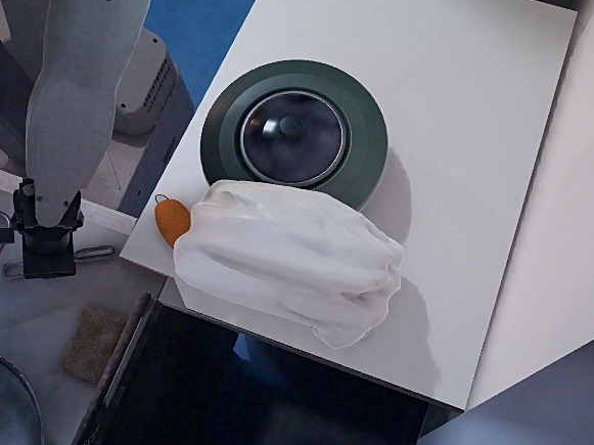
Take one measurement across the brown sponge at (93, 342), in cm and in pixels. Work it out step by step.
Actual span: about 9.7 cm
Endpoints: (79, 376), (107, 311)
Span in pixels = sqrt((107 - 79)^2 + (376 - 311)^2) = 71 px
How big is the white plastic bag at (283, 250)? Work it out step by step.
Actual span: about 27.4 cm
Endpoints: (191, 210), (390, 297)
Span in pixels = sqrt((390 - 191)^2 + (297 - 210)^2) = 217 px
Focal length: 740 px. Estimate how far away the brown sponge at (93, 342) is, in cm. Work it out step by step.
Distance = focal length * actual span / span in pixels = 740 * 9.7 / 71 = 101.1 cm
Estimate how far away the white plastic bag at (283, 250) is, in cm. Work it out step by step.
Distance = focal length * actual span / span in pixels = 740 * 27.4 / 217 = 93.4 cm
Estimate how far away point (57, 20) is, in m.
0.808
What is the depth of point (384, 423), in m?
1.788
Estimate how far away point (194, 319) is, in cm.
133.1
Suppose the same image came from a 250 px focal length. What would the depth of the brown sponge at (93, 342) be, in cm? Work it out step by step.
Distance = focal length * actual span / span in pixels = 250 * 9.7 / 71 = 34.2 cm
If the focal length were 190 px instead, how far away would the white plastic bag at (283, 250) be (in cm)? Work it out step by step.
Distance = focal length * actual span / span in pixels = 190 * 27.4 / 217 = 24.0 cm
